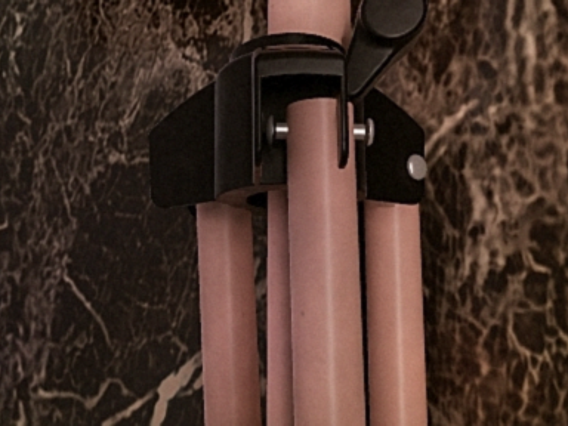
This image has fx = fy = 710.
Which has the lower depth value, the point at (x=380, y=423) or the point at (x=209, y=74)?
The point at (x=380, y=423)
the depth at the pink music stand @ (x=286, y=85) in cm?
14.1 cm
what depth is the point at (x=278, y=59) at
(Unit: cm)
12.3 cm
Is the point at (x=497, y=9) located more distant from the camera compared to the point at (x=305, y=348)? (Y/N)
Y
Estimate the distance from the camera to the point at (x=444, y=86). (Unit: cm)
18.3 cm
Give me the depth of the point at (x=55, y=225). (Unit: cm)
26.2 cm
